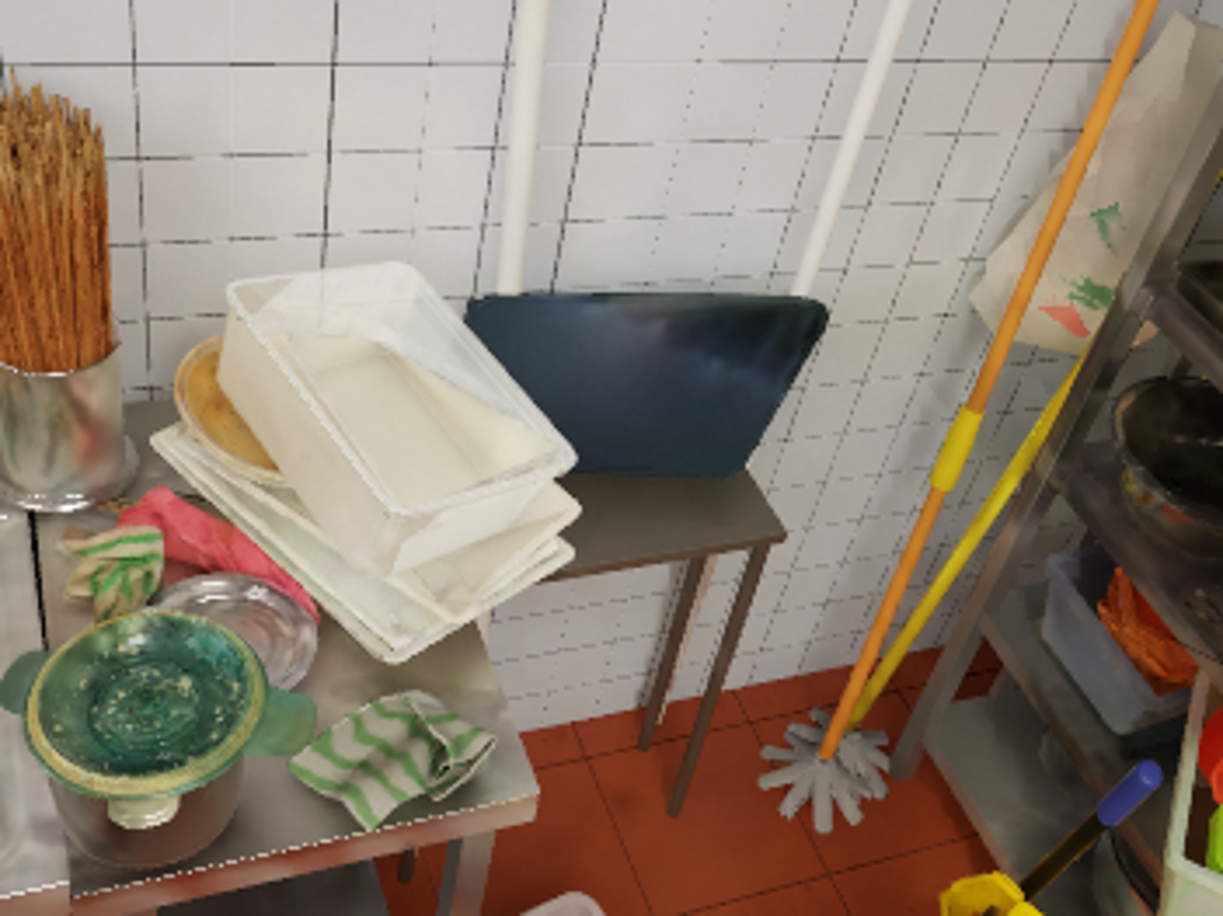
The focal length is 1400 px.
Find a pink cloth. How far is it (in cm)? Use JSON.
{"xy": [203, 545], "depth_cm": 137.2}
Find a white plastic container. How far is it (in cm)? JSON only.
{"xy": [385, 290], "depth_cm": 149.7}
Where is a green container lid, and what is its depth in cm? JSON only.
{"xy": [92, 726], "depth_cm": 109.3}
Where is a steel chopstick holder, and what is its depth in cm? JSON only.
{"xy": [54, 419], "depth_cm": 134.2}
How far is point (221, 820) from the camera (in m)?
1.144
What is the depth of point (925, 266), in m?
1.903
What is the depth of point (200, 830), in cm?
112.3
